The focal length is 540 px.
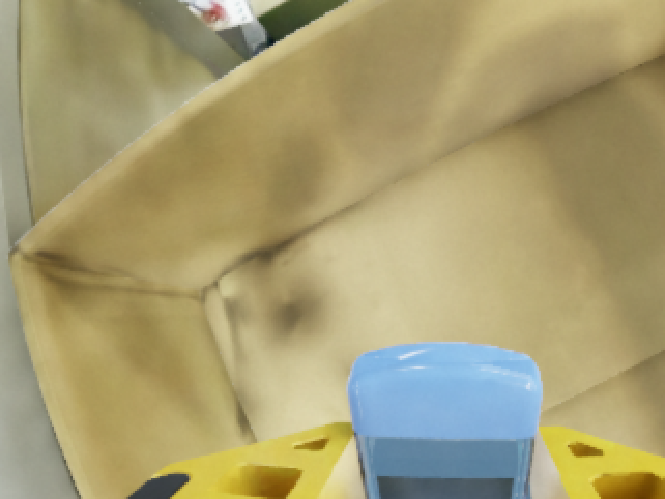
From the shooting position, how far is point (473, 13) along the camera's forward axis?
0.174 meters

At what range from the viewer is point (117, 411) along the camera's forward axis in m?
0.212

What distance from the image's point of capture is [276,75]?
172 millimetres

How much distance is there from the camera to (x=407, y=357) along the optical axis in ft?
0.271

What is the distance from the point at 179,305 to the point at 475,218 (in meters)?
0.172

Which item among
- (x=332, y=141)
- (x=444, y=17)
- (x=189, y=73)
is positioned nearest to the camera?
(x=444, y=17)

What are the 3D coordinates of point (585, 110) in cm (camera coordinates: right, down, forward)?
(13.1, -7.6, 25.4)

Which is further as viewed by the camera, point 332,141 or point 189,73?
point 189,73

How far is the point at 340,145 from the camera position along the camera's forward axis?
0.758 ft

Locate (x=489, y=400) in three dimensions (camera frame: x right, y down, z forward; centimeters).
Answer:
(2.3, 2.3, 7.6)

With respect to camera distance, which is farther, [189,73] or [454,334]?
[189,73]

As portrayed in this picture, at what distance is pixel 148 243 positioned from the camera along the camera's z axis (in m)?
0.240

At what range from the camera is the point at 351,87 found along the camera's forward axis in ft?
0.636

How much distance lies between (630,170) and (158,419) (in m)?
0.263

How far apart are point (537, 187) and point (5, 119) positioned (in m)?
0.281

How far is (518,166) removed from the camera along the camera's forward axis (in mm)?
263

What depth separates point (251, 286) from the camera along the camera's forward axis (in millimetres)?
309

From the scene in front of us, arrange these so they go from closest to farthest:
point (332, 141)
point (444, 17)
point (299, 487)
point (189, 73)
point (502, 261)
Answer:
point (299, 487), point (444, 17), point (332, 141), point (502, 261), point (189, 73)

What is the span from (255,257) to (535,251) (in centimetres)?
15.7

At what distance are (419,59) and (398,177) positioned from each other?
0.324 ft

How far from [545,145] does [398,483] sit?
220mm

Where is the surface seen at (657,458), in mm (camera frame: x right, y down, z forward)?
(47, 32, 65)
